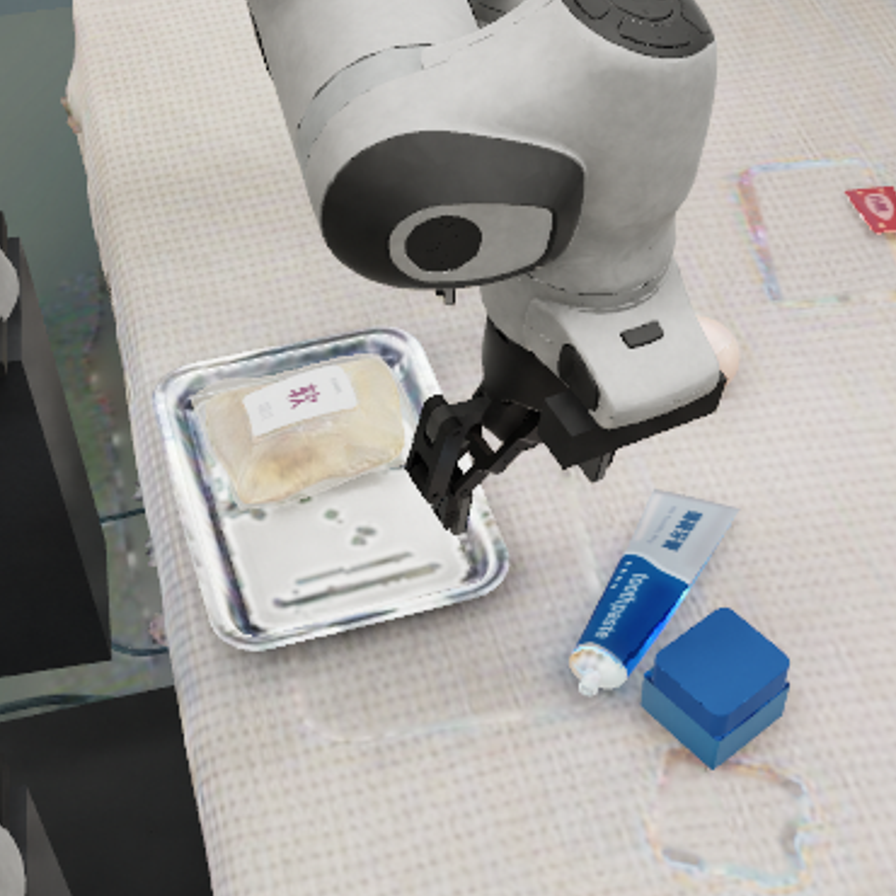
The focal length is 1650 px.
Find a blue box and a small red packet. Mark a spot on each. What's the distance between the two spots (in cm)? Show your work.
Blue box: pixel (742, 684), depth ≈ 92.8 cm
Small red packet: pixel (880, 199), depth ≈ 128.5 cm
Gap across the image ≈ 37.7 cm
Depth gap = 128.5 − 92.8 = 35.7 cm
Straight-line distance = √(gap across the image² + depth gap²) = √(37.7² + 35.7²) = 51.9 cm
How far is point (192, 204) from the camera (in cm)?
128.7
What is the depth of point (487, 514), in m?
1.056
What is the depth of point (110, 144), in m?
1.338
